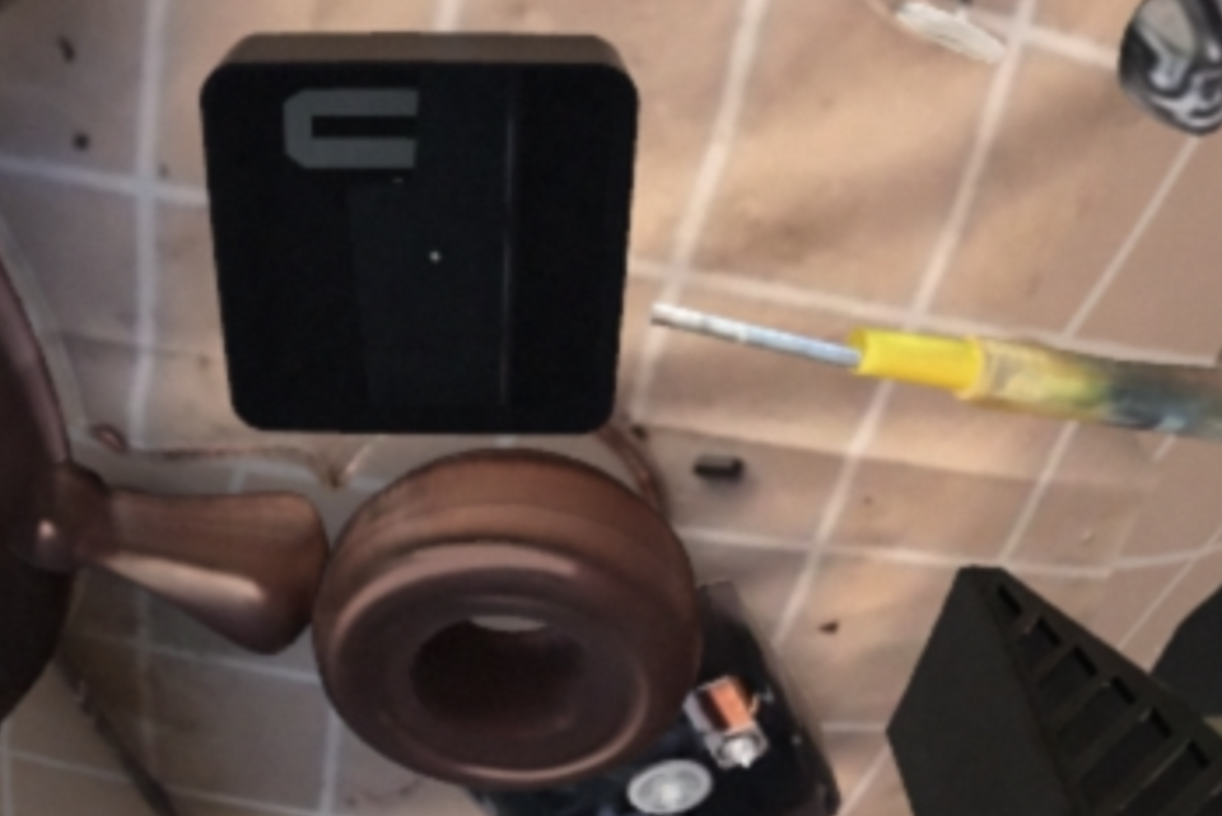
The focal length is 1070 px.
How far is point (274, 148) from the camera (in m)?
0.151
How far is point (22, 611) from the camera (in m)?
0.162
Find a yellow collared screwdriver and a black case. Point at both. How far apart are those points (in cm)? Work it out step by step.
Yellow collared screwdriver: at (1048, 372), depth: about 15.4 cm
Black case: at (565, 316), depth: about 16.3 cm
Gap across the image: about 7.9 cm
Depth gap = 16.3 - 15.4 = 0.9 cm
Total distance = sqrt(gap across the image^2 + depth gap^2) = sqrt(7.9^2 + 0.9^2) = 8.0 cm
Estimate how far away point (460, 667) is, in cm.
16.2
